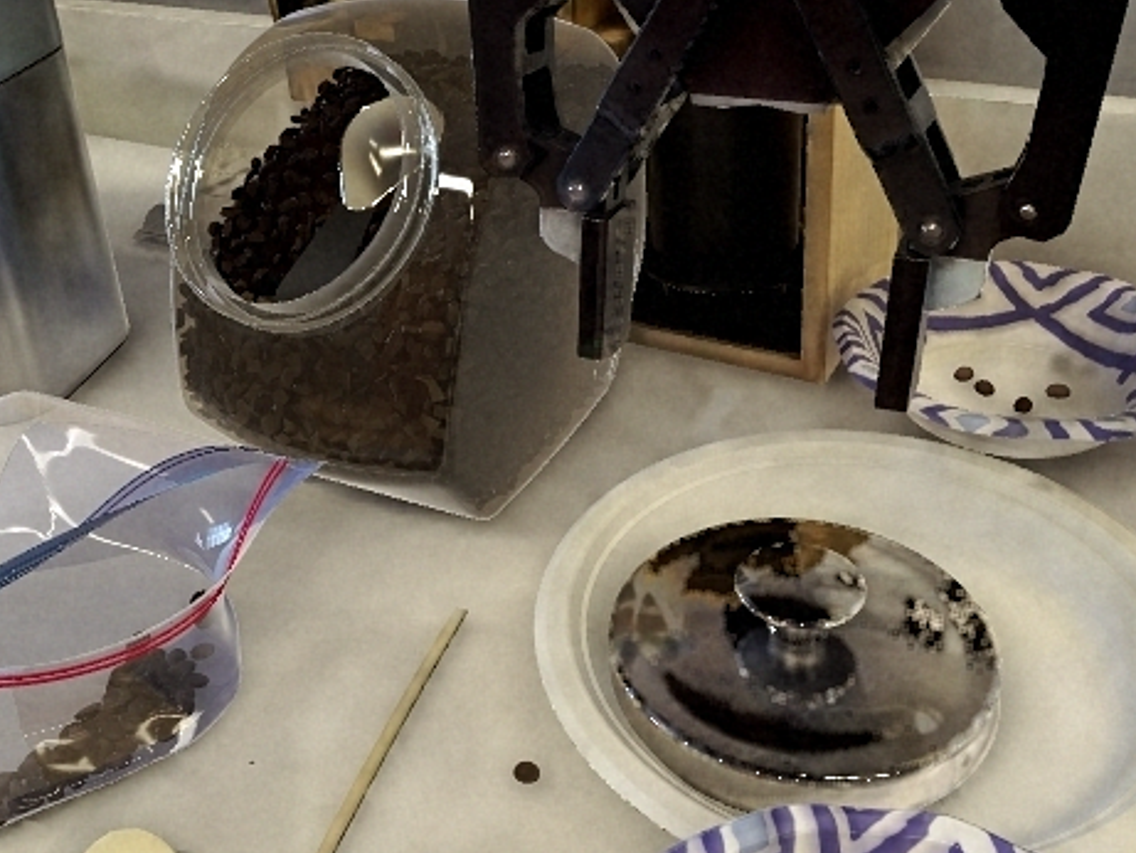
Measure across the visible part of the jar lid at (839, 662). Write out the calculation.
Physical span ~ 12.6 cm
Edge pixels: (611, 669), (1000, 658)
Span in pixels = sqrt((1000 - 611)**2 + (669 - 658)**2) = 389 px
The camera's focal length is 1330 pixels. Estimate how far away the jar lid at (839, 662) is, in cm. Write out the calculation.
Depth = focal length * physical span / span in pixels = 1330 * 12.6 / 389 = 43.1 cm
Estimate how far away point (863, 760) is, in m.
0.40
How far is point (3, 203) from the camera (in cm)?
62.8
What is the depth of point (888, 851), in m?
0.36
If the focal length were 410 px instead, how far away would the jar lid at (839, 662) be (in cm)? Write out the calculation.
Depth = focal length * physical span / span in pixels = 410 * 12.6 / 389 = 13.3 cm
